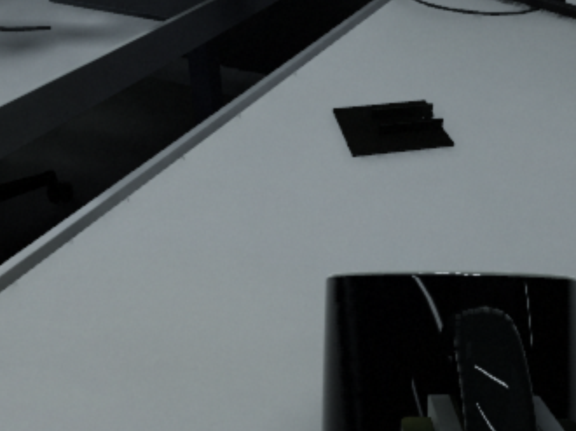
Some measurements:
How far into the scene is the long black bar at (550, 2), counting from the camera? A rough figure will do. Reply in plain English. Answer: The camera is separated from the long black bar at (550, 2) by 0.70 meters.
Which is the far one, the small flat black rectangle at (384, 129) or the point at (144, 384)? Reply in plain English. Answer: Of the small flat black rectangle at (384, 129) and the point at (144, 384), the one farther from the camera is the small flat black rectangle at (384, 129).
Tell me the distance between the camera and the point at (187, 220). A rough figure will do. Reply in plain English. Answer: From the lens, the point at (187, 220) is about 0.41 meters away.
Does the point at (548, 356) lie farther from the camera than the point at (517, 426)? (Y/N) Answer: Y
Which has the larger distance to the camera, the point at (306, 18) or the point at (494, 82)? Reply in plain English. Answer: Checking the point at (306, 18) against the point at (494, 82), the farther from the camera turns out to be the point at (306, 18).
Need depth of the point at (88, 170) from the camera. A rough figure will do. Reply in plain English. Answer: In camera coordinates, the point at (88, 170) has a depth of 1.88 meters.
Estimate how far the long black bar at (550, 2) lies from the small flat black rectangle at (384, 129) in the physical scene. A rough figure will do. Reply in plain English. Answer: A string stretched from the small flat black rectangle at (384, 129) to the long black bar at (550, 2) would measure 0.35 meters.
Calculate the distance from the point at (187, 220) to the point at (548, 356). A rough figure will do. Reply in plain English. Answer: The real-world distance between the point at (187, 220) and the point at (548, 356) is approximately 0.27 meters.
